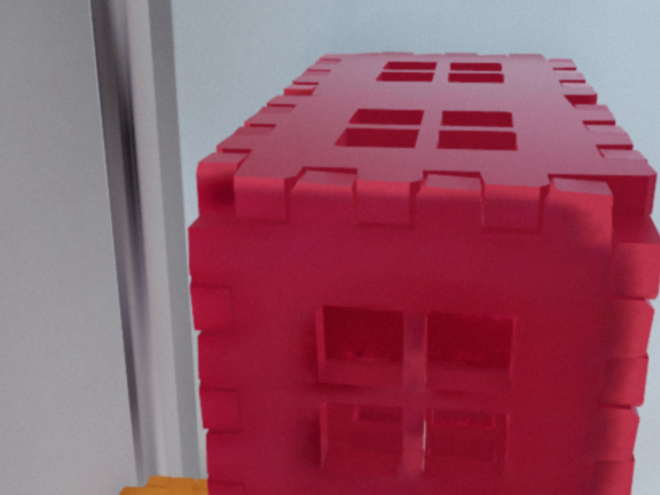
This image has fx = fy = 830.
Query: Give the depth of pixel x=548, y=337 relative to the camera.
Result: Approximately 92 millimetres.
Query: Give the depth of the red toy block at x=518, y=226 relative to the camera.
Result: Approximately 89 millimetres.
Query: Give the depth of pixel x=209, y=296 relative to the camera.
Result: Approximately 98 millimetres.
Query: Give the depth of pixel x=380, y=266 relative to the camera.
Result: Approximately 93 millimetres.
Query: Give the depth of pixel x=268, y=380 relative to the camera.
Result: Approximately 100 millimetres.
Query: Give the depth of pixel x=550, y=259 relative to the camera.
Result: Approximately 89 millimetres.
